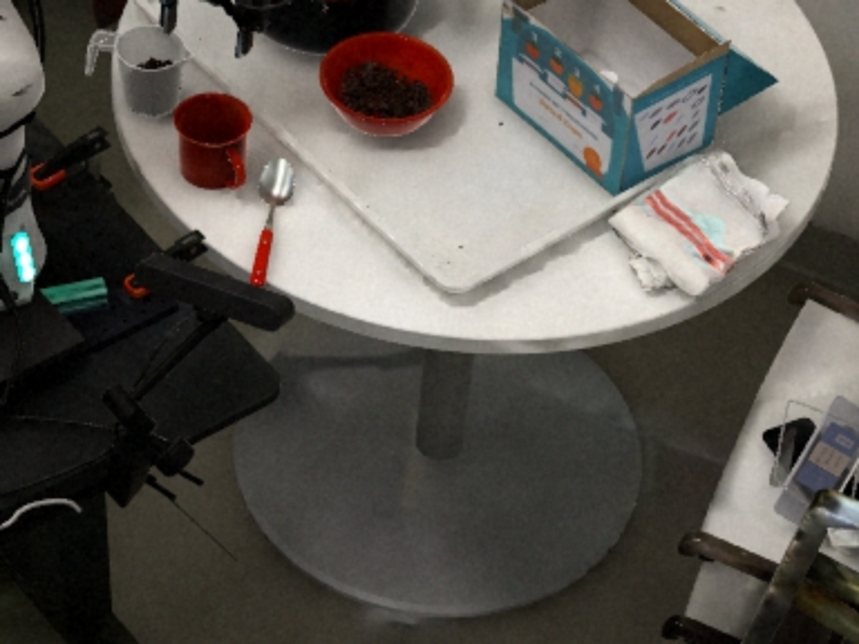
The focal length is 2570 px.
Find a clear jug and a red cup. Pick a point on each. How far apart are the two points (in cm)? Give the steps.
Clear jug: pixel (139, 95), depth ≈ 307.8 cm
Red cup: pixel (229, 121), depth ≈ 305.5 cm
Gap in the image plane ≈ 11.5 cm
Depth gap = 307.8 - 305.5 = 2.3 cm
Total distance = sqrt(gap in the image plane^2 + depth gap^2) = sqrt(11.5^2 + 2.3^2) = 11.7 cm
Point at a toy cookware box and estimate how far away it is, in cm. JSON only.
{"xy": [638, 133], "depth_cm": 302.9}
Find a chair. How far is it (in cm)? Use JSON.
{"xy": [777, 618], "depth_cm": 289.0}
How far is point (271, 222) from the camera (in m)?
3.000
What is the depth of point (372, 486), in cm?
369.1
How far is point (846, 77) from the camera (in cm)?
382.6
